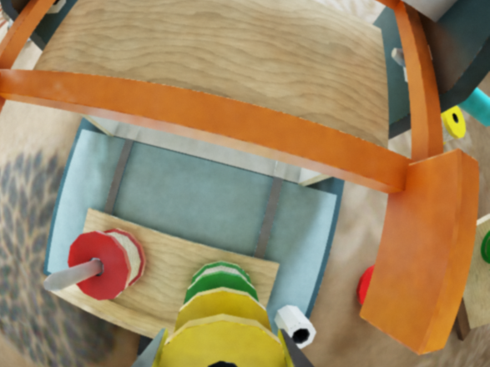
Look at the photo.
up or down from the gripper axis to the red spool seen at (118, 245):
up
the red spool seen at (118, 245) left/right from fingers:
6.5 cm to the left
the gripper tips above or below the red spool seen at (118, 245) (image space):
below
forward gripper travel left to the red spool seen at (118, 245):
5.2 cm
